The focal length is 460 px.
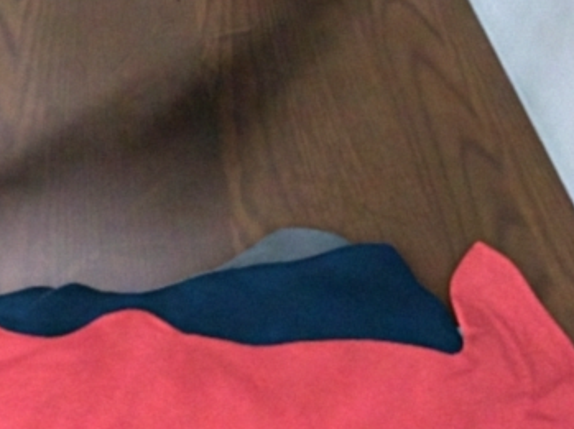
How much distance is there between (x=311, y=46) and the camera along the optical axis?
0.555m

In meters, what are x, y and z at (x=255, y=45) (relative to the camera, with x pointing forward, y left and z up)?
(0.552, 0.030, 0.188)

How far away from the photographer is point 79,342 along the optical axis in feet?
1.134

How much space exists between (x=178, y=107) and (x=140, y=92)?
42 millimetres

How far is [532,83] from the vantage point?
0.500 m

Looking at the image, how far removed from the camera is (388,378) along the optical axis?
1.079 ft

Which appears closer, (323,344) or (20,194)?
(323,344)

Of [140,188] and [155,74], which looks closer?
[140,188]

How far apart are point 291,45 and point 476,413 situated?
43.9 cm

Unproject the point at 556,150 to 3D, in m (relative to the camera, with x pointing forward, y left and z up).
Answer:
(0.469, -0.295, 0.070)

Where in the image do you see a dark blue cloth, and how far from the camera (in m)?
(361, 301), 0.366 m

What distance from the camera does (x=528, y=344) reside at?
35.9 centimetres

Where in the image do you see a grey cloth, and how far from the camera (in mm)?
(267, 252), 406 mm

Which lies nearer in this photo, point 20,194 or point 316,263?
point 316,263

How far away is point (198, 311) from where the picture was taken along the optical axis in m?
0.359

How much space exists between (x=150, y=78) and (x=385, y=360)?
1.236 feet

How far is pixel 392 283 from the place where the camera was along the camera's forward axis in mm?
382

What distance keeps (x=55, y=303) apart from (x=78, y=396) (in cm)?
7.6

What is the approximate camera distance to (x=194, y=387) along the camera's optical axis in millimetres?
324
